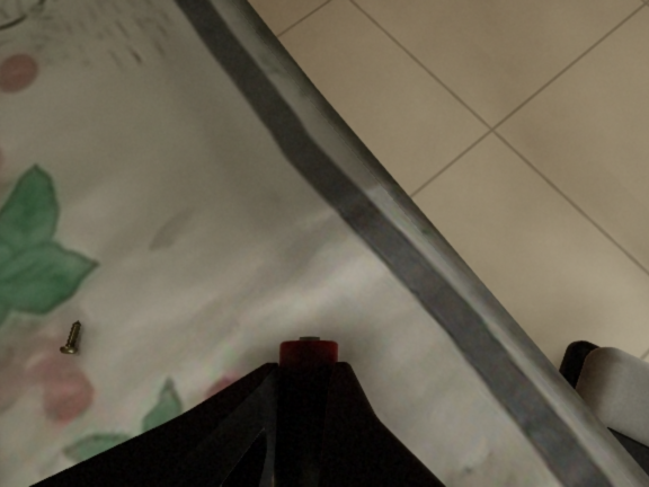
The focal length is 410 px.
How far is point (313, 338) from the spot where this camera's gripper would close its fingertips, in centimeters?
1.1

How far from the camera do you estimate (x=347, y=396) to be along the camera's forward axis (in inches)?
2.70

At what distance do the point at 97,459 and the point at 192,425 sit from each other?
0.039 ft

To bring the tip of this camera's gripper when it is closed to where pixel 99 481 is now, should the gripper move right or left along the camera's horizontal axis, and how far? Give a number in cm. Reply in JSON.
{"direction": "left", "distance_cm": 2.0}

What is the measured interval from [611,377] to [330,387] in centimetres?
77.8

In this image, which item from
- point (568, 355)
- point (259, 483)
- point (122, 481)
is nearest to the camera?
point (122, 481)

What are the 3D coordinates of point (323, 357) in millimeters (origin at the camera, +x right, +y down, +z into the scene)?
(0, 26, 92)

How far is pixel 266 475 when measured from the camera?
0.272ft

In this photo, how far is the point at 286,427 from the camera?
0.089 m

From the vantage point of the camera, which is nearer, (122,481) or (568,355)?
(122,481)

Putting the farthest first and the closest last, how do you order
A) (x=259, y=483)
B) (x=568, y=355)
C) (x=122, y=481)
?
1. (x=568, y=355)
2. (x=259, y=483)
3. (x=122, y=481)

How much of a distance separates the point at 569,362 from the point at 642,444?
0.570 feet

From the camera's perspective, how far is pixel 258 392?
0.253 feet

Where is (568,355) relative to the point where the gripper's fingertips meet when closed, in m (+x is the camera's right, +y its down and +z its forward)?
(0.487, 0.193, 0.668)

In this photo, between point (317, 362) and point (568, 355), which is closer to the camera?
point (317, 362)

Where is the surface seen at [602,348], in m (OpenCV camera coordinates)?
(0.498, 0.193, 0.686)

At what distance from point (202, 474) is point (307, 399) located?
1.45 inches

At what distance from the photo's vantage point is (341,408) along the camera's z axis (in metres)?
0.063

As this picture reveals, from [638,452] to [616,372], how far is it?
12.2 cm

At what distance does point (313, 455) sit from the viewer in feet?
0.283

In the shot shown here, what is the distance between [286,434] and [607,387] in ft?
2.510

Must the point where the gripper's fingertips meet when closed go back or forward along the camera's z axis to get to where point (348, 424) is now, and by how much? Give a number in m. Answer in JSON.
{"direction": "back", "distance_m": 0.040}

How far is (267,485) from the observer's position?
0.084m

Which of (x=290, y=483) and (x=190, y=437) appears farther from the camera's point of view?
(x=290, y=483)

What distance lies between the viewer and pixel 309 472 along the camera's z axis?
0.279ft

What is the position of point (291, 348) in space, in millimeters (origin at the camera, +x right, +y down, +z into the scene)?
(-7, 24, 93)

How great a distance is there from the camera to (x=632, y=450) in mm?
604
